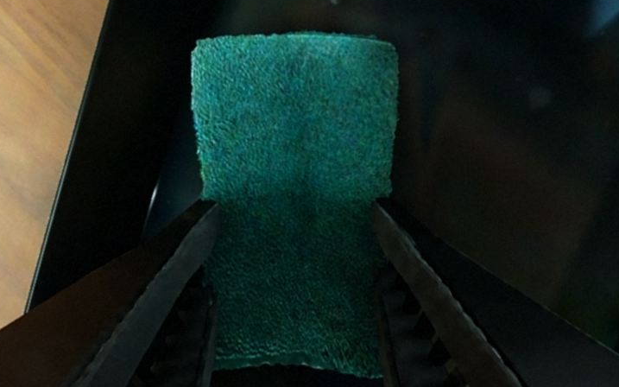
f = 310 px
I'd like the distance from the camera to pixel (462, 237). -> About 0.114 m.
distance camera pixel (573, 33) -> About 0.102 m.
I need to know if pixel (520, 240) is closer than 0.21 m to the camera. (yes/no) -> Yes.
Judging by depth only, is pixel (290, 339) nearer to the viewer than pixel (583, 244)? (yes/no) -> Yes.
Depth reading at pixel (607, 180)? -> About 0.109 m.
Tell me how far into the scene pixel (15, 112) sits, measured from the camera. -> About 0.121 m.
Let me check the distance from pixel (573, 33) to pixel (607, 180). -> About 0.049 m.
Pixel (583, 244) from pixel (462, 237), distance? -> About 0.038 m.
